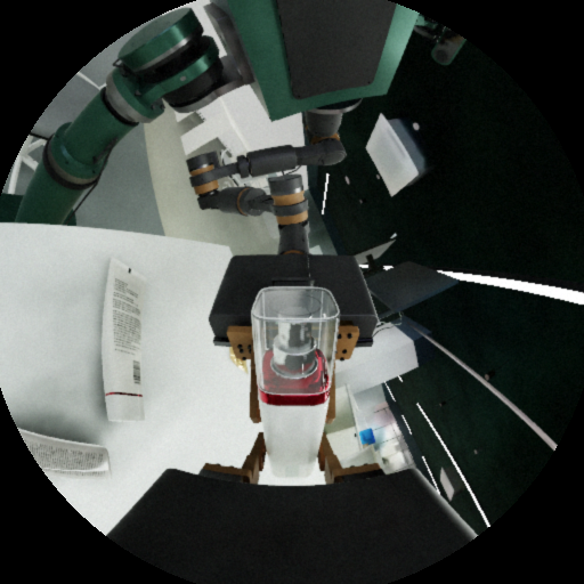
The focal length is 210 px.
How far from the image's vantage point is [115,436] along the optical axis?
0.12 metres

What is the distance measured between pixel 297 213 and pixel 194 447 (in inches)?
13.99

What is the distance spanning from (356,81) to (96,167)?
1.512 ft

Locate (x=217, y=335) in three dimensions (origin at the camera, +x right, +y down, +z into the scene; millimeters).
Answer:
(-66, 39, 176)

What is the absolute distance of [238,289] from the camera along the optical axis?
0.592ft

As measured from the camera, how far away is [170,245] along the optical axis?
1.090 feet

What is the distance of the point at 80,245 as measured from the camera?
14.6cm

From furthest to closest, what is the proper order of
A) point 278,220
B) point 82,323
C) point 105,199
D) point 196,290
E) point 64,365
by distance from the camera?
point 105,199, point 196,290, point 278,220, point 82,323, point 64,365

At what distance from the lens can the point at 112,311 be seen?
6.20 inches

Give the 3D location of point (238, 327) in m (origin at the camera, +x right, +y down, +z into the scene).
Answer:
(-0.039, 0.027, 0.152)

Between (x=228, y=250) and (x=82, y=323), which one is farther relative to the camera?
(x=228, y=250)

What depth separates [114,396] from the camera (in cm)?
12.0

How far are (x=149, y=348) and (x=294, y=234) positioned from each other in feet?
0.78

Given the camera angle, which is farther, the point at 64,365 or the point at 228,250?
the point at 228,250

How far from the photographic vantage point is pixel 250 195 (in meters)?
0.35

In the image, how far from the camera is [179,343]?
27.3 cm

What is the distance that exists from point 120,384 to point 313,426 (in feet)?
0.54
